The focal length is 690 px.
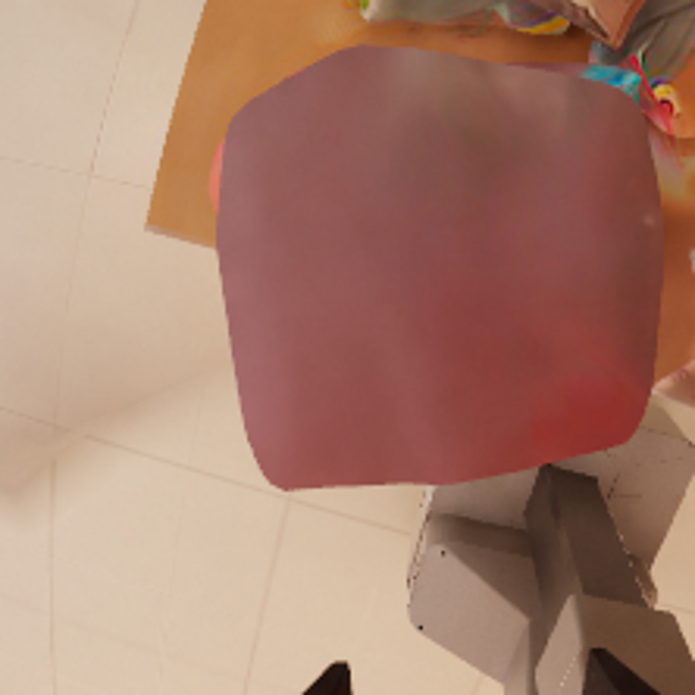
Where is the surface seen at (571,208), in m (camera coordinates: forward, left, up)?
(0.266, -0.087, 0.058)

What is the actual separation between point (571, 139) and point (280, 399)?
166 mm

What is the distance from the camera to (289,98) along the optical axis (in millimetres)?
279

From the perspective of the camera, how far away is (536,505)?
1220mm

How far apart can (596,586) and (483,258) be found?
77.9cm

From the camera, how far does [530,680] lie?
3.331ft

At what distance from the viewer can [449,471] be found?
306mm

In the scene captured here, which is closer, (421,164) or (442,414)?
(421,164)

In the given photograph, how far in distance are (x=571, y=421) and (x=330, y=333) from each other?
0.11 m

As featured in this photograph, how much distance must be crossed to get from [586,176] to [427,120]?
6.7cm

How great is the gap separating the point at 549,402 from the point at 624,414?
36 mm

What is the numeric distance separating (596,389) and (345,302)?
113mm

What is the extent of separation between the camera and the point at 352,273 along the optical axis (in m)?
0.28

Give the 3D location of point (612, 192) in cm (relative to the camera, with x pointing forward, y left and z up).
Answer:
(26.4, -10.4, 6.6)

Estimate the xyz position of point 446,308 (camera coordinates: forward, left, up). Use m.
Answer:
(0.276, -0.039, 0.016)

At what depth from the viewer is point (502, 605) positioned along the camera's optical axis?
1.14 metres

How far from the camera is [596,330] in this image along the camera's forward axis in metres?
0.28

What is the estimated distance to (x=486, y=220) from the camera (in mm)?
269

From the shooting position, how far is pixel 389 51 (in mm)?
270
